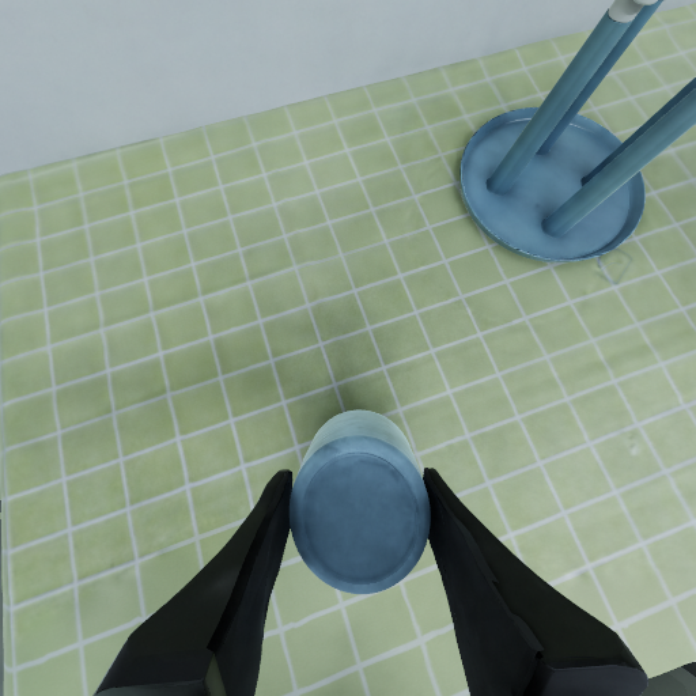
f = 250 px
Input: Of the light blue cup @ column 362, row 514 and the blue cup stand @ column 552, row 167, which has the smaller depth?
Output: The light blue cup
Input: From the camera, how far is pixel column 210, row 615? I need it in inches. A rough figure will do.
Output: 2 in
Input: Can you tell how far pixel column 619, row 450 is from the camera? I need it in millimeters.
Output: 213 mm
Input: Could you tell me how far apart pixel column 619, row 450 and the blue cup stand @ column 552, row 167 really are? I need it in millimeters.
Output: 284 mm
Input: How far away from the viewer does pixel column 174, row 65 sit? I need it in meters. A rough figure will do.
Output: 0.24 m
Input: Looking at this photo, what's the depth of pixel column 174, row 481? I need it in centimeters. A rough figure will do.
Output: 21 cm
